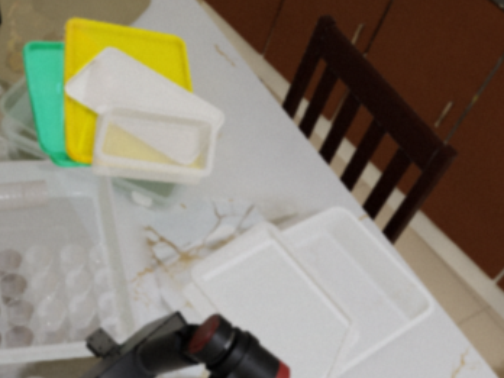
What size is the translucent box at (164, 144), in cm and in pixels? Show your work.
True span ≈ 19.6 cm
Edge pixels: (94, 136), (214, 150)
Span in the image = √((214 - 94)² + (150 - 136)²) = 121 px
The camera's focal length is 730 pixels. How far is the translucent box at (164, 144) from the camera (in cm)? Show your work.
Distance = focal length × true span / span in the image = 730 × 19.6 / 121 = 118.2 cm
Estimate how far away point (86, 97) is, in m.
1.249
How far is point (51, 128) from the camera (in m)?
1.222
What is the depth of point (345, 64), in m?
1.482
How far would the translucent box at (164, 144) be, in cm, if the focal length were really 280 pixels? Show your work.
Distance = focal length × true span / span in the image = 280 × 19.6 / 121 = 45.4 cm
